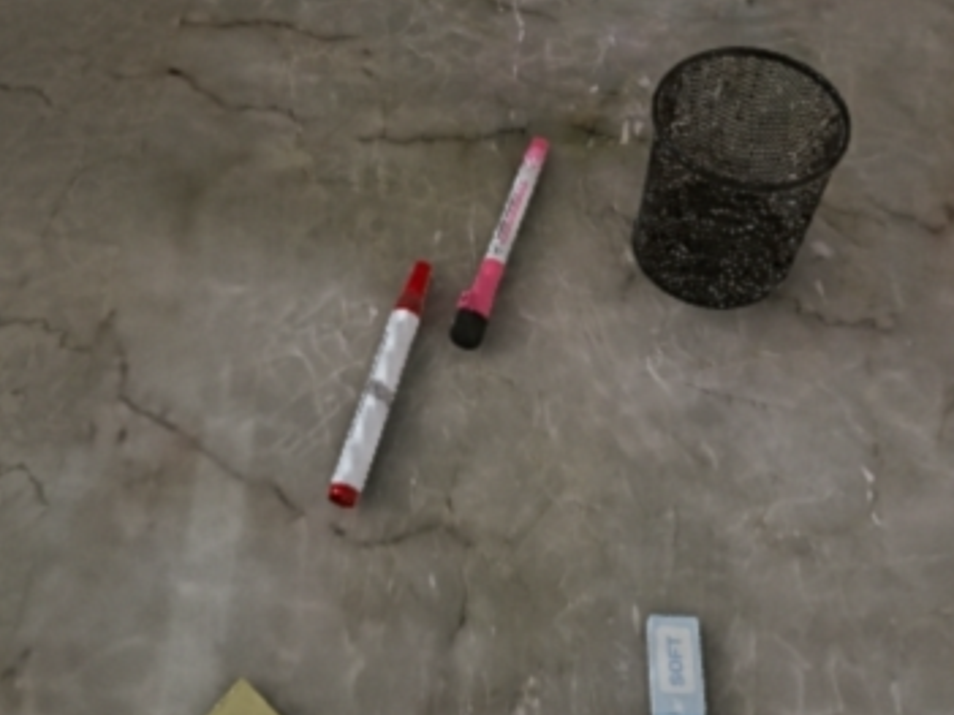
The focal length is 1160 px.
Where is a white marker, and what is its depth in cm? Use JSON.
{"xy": [387, 384], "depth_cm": 53.8}
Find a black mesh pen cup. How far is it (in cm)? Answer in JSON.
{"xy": [664, 256], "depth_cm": 57.0}
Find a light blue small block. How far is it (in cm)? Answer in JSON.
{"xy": [675, 661], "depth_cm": 46.4}
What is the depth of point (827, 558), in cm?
50.0
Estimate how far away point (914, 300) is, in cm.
58.2
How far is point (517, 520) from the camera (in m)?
0.51
